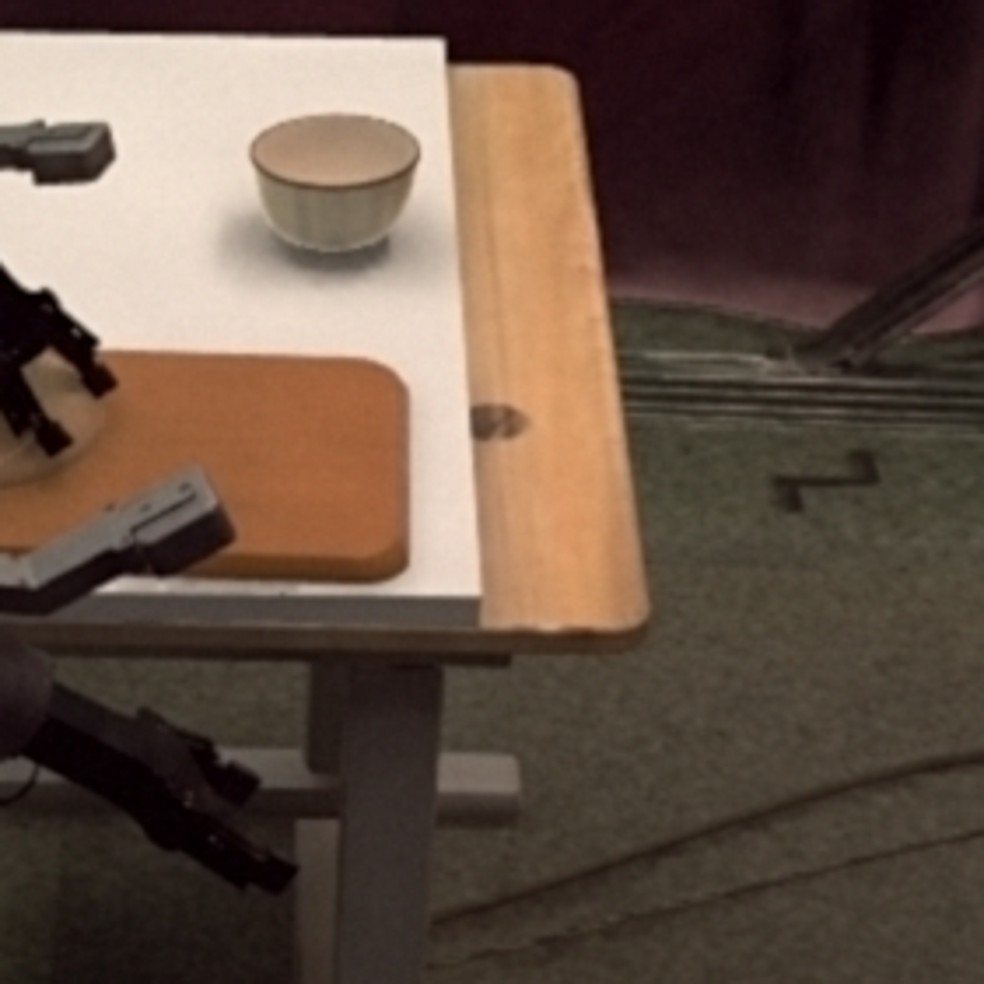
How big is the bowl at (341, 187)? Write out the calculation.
Real size ≈ 10.6 cm
Opposite edges: (255, 185), (413, 185)
Apparent size = 413 - 255 = 158 px
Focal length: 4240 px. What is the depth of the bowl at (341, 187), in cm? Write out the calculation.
Depth = focal length · real size / apparent size = 4240 · 10.6 / 158 = 284.5 cm
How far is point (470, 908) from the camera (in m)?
3.314
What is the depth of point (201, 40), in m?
3.172
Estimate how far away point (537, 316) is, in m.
2.841
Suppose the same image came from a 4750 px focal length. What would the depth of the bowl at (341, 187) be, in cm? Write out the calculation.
Depth = focal length · real size / apparent size = 4750 · 10.6 / 158 = 318.7 cm
